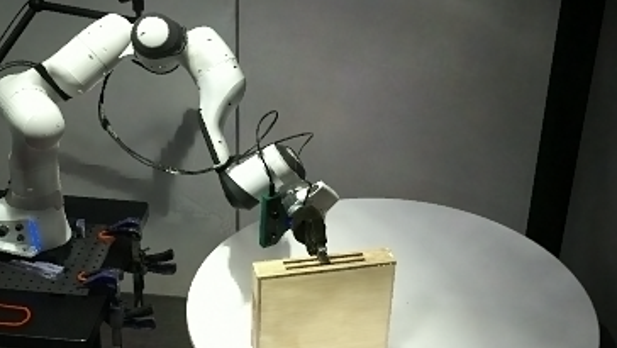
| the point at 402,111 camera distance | 3.36 metres |
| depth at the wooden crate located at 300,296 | 2.20 metres |
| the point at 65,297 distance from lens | 2.42 metres |
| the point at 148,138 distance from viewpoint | 3.48 metres |
